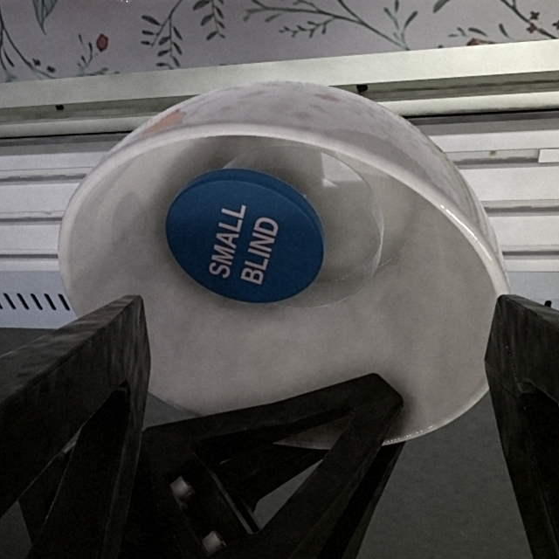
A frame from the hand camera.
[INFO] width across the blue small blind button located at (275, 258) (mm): 48
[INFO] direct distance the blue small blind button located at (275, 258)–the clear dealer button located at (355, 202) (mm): 30
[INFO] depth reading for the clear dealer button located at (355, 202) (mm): 180
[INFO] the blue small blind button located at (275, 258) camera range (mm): 192
